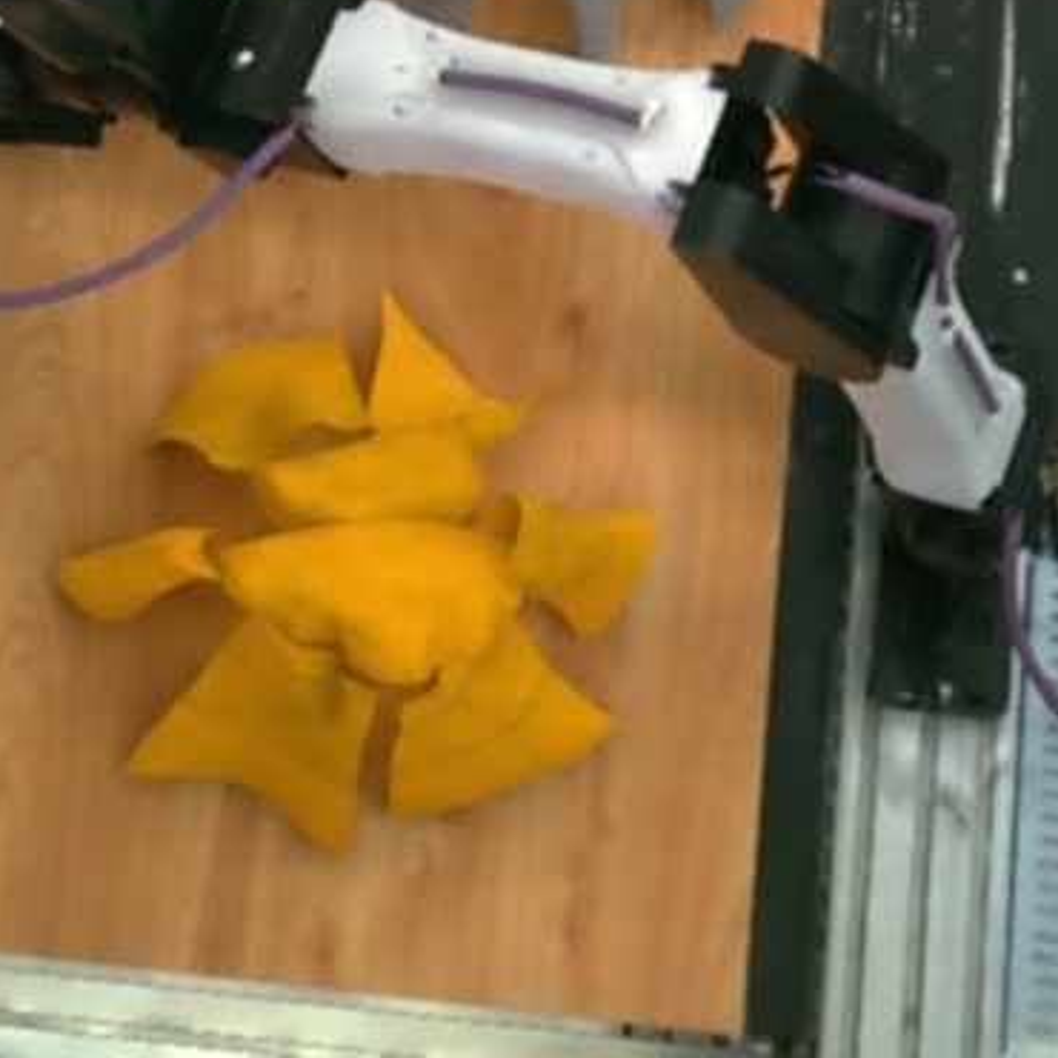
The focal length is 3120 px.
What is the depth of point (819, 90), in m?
1.201
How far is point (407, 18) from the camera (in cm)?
127.6
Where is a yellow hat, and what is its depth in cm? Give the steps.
Position in the image: (404, 570)
Endpoints: (267, 343), (454, 805)
Span in pixels = √((454 - 267)² + (805 - 343)²) = 498 px
Real span ≈ 24.3 cm
Depth = focal length × real span / span in pixels = 3120 × 24.3 / 498 = 152.2 cm
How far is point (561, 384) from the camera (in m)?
1.569
